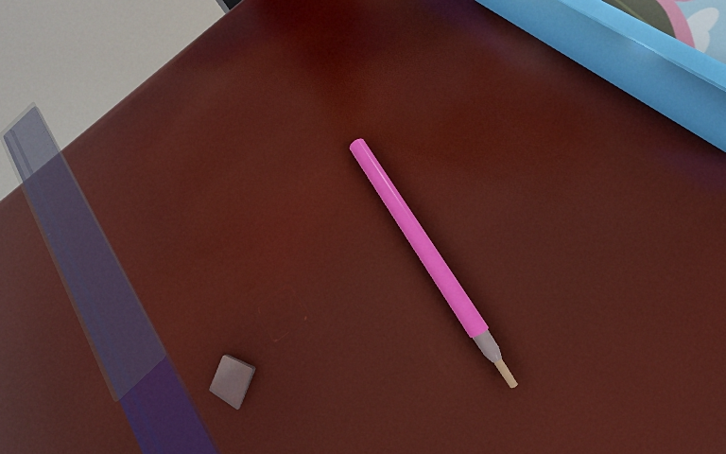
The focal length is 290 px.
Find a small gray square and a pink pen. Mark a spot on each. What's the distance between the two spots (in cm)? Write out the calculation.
Small gray square: at (239, 379), depth ≈ 11.8 cm
Pink pen: at (412, 234), depth ≈ 11.0 cm
Offset in the image plane ≈ 9.2 cm
Depth offset = 11.8 − 11.0 = 0.8 cm
Straight-line distance = √(offset in the image plane² + depth offset²) = √(9.2² + 0.8²) = 9.2 cm
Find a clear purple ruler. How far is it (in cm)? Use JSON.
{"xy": [125, 338], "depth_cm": 13.2}
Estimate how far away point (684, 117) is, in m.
0.102
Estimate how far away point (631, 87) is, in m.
0.108
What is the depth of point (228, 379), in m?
0.119
